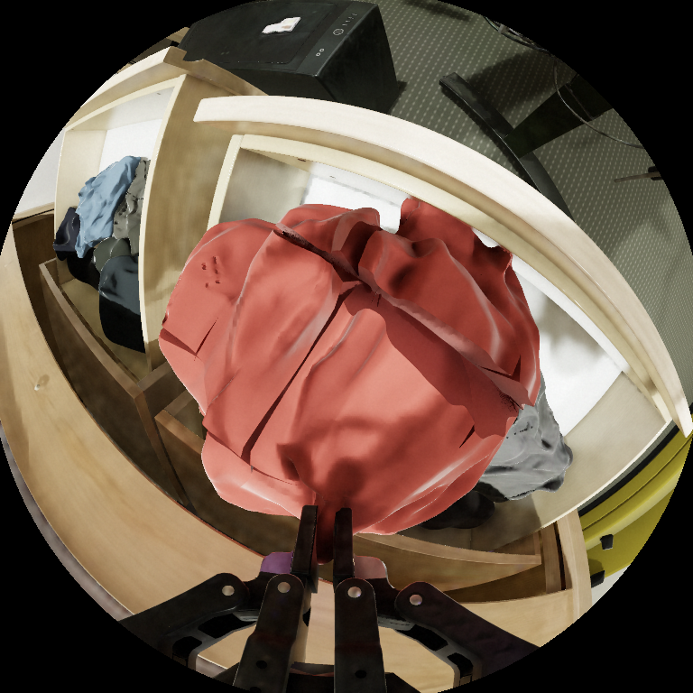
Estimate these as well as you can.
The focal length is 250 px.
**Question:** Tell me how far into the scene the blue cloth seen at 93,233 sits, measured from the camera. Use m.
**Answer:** 0.268

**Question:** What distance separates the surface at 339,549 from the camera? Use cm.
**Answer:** 6.9

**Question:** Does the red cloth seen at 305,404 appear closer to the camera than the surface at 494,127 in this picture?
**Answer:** Yes.

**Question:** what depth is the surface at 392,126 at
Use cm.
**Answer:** 8.1

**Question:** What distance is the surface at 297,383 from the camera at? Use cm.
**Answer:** 10.6

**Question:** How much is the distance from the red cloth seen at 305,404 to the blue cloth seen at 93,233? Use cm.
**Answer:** 57.5

